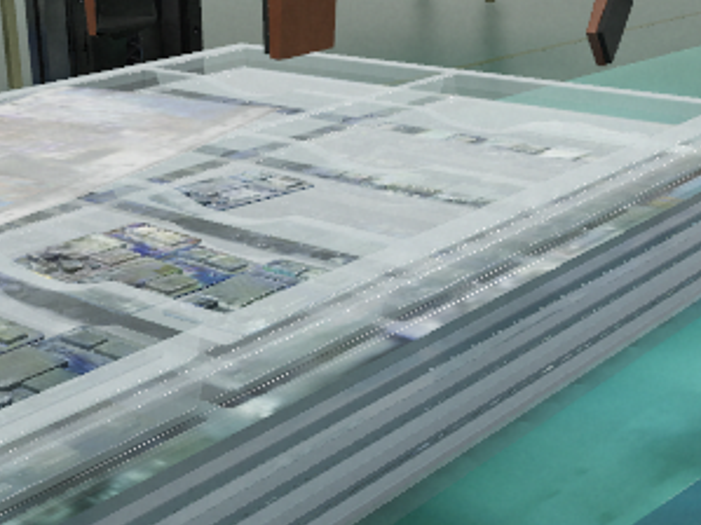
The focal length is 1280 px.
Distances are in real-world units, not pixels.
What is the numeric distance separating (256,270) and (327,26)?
0.268 feet

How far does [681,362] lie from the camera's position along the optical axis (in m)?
0.528

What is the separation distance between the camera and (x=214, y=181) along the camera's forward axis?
51.8 centimetres

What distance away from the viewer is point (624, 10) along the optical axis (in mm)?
616

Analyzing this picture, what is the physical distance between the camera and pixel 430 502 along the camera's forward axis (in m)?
0.419

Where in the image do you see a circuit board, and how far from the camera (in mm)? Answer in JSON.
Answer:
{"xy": [240, 191], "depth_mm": 506}

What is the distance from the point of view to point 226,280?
406mm

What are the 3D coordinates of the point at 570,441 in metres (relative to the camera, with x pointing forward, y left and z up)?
(0.461, -0.079, -0.064)

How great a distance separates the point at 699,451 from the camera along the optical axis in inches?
17.87

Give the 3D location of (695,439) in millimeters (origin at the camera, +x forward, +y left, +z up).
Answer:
(462, -123, -63)

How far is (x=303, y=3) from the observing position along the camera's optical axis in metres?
0.391

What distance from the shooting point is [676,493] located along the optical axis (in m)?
0.425
